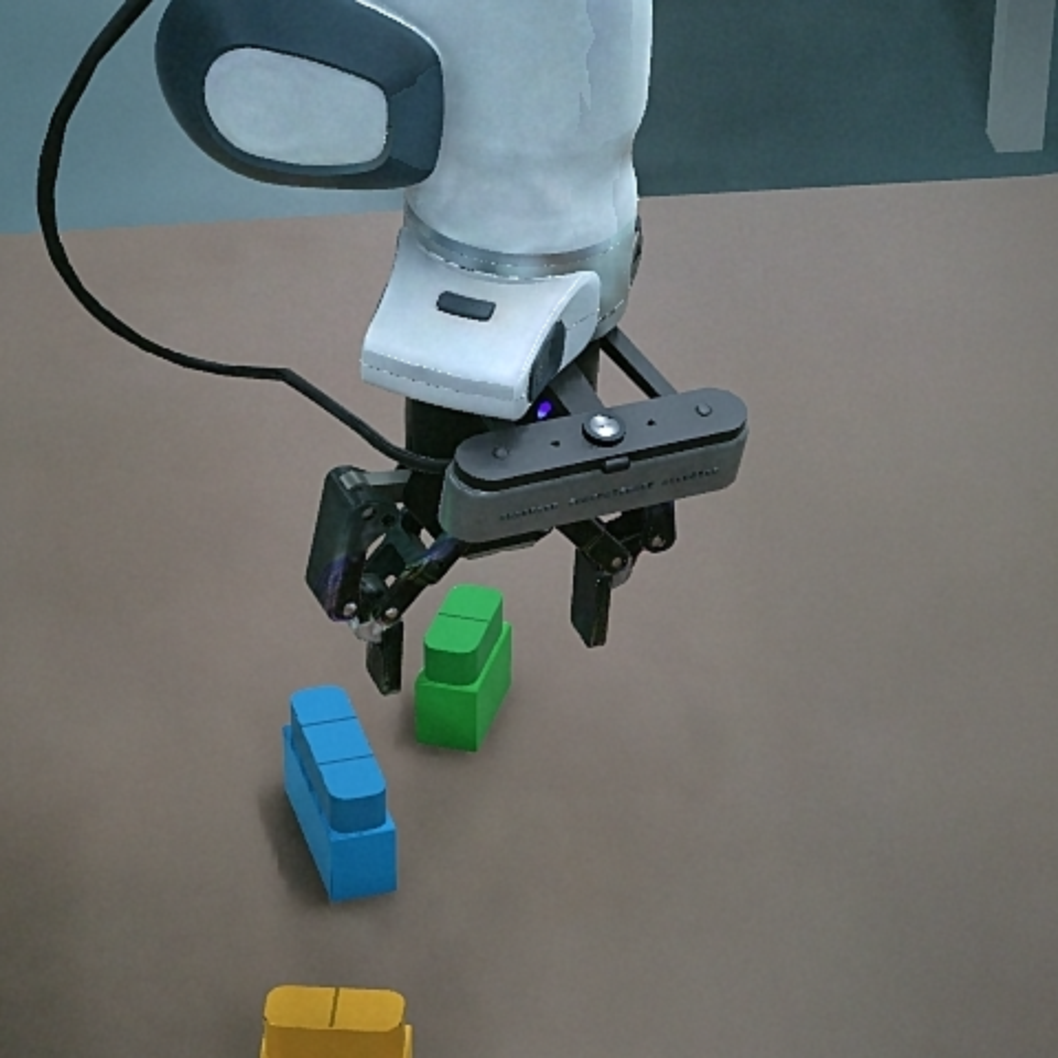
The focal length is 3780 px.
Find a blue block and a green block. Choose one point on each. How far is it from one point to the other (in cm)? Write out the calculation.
Blue block: at (351, 796), depth ≈ 172.5 cm
Green block: at (457, 642), depth ≈ 183.0 cm
Gap across the image ≈ 8.3 cm
Depth gap = 183.0 - 172.5 = 10.5 cm
Distance = √(gap across the image² + depth gap²) = √(8.3² + 10.5²) = 13.4 cm
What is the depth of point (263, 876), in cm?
177.0
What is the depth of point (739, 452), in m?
1.43
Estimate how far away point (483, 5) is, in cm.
133.9
